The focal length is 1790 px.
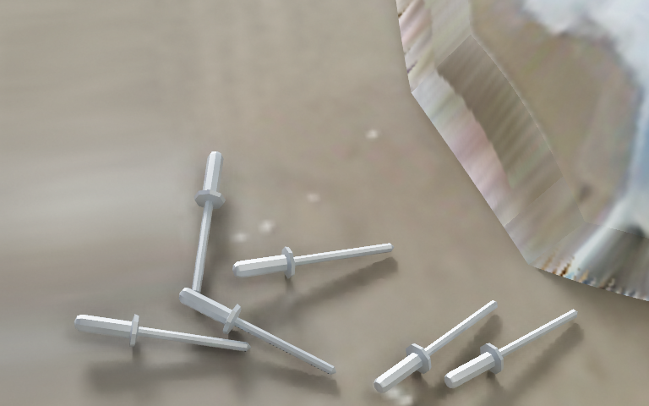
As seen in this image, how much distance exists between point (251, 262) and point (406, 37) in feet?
0.296

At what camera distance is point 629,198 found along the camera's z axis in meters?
0.433

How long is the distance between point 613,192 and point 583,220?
1.0 cm

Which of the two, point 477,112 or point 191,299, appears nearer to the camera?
point 191,299

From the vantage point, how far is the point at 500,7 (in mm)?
460

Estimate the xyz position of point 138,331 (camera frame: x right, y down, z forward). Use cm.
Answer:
(-4.3, 2.9, 40.9)

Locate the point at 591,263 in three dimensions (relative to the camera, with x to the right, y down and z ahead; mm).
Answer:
(65, 15, 433)

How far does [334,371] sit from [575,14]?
0.114 m

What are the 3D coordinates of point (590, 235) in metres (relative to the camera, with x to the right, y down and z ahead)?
(0.064, 0.008, 0.432)

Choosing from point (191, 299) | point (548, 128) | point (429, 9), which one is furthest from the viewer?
point (429, 9)

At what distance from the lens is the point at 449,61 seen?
0.461 metres

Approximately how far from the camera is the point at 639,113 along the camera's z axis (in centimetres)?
44.0

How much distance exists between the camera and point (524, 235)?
1.438 ft

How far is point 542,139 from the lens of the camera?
1.445 feet

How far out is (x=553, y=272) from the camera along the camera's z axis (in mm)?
435

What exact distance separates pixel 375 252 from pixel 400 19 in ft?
0.264

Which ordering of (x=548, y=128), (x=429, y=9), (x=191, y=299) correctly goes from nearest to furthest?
(x=191, y=299), (x=548, y=128), (x=429, y=9)

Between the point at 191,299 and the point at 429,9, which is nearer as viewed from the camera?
the point at 191,299

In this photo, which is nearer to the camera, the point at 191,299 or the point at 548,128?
the point at 191,299

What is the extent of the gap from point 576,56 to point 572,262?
0.174ft

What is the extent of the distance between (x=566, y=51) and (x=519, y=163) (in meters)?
0.031

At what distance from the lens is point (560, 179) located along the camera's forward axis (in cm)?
43.6

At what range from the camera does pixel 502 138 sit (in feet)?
1.467
